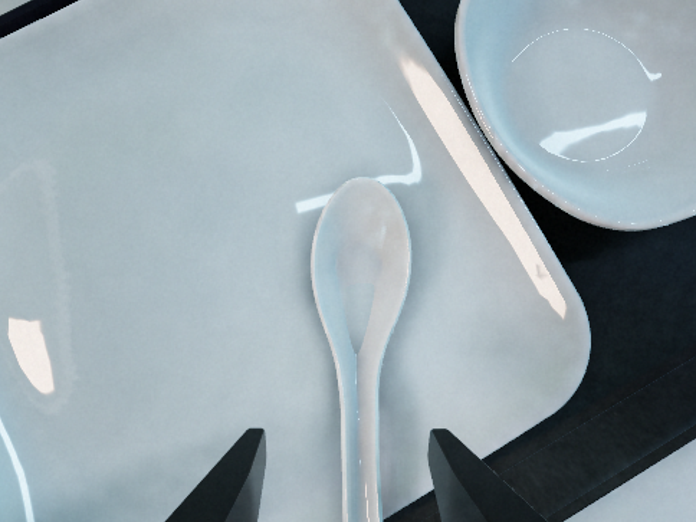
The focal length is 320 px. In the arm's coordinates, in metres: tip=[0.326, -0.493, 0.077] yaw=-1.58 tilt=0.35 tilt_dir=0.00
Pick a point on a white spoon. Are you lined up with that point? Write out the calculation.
White spoon: at (378, 233)
Going straight down, the gripper lands at: (341, 391)
Gap right in the picture ≈ 0.015 m
Gap up in the picture ≈ 0.062 m
Picture right, in the arm's axes = (cos(yaw), sin(yaw)) = (cos(-1.58), sin(-1.58)) = (-0.009, -1.000)
Picture up, in the arm's axes = (-sin(yaw), cos(yaw)) = (1.000, -0.009)
Move = gap right * picture right + gap up * picture up = 0.015 * (-0.009, -1.000) + 0.062 * (1.000, -0.009) = (0.062, -0.016) m
New position = tip + move = (0.326, -0.493) + (0.062, -0.016) = (0.388, -0.509) m
Distance to move = sqrt(0.062^2 + (-0.016)^2) = 0.064 m
Lined up (within 0.02 m)? 0.064 >= 0.02, so no
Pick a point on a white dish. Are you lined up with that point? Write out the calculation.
White dish: at (623, 16)
Going straight down, the gripper lands at: (341, 391)
Gap right in the picture ≈ 0.131 m
Gap up in the picture ≈ 0.165 m
Picture right, in the arm's axes = (cos(yaw), sin(yaw)) = (cos(-1.58), sin(-1.58)) = (-0.009, -1.000)
Picture up, in the arm's axes = (-sin(yaw), cos(yaw)) = (1.000, -0.009)
Move = gap right * picture right + gap up * picture up = 0.131 * (-0.009, -1.000) + 0.165 * (1.000, -0.009) = (0.164, -0.132) m
New position = tip + move = (0.326, -0.493) + (0.164, -0.132) = (0.490, -0.625) m
Distance to move = sqrt(0.164^2 + (-0.132)^2) = 0.211 m
Lined up (within 0.02 m)? 0.211 >= 0.02, so no
